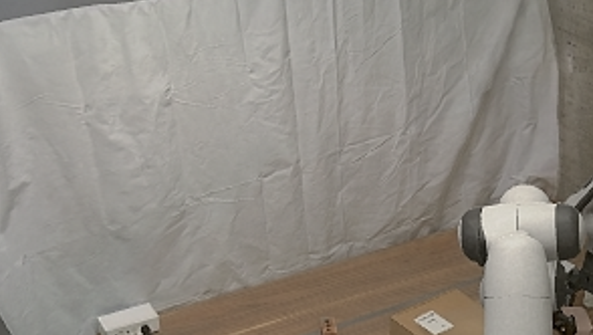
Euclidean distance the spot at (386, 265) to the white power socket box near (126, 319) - 0.74 meters
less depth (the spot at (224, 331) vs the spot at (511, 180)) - the spot at (224, 331)
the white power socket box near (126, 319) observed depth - 2.37 meters
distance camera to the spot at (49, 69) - 2.05 meters
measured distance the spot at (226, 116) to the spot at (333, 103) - 0.30 meters
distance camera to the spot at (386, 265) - 2.67 meters
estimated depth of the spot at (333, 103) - 2.47 meters
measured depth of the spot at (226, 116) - 2.33 meters
